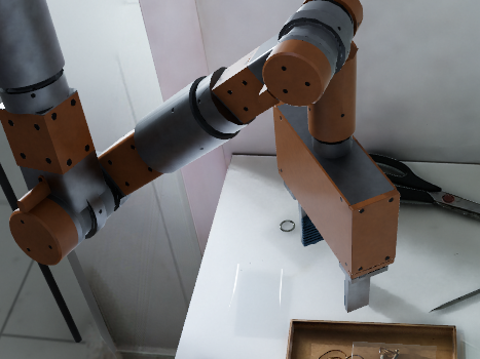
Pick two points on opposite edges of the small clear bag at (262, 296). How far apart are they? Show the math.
Actual span ≈ 5.5 cm
Edges: (231, 293), (282, 298)
Apparent span = sqrt((282 - 231)^2 + (298 - 293)^2) = 51 px
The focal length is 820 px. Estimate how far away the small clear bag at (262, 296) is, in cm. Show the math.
Depth = focal length * actual span / apparent span = 820 * 5.5 / 51 = 88.4 cm
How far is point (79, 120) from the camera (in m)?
0.744
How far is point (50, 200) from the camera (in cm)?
76.0
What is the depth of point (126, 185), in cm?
78.4
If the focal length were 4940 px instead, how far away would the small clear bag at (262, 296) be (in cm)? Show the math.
Depth = focal length * actual span / apparent span = 4940 * 5.5 / 51 = 532.7 cm
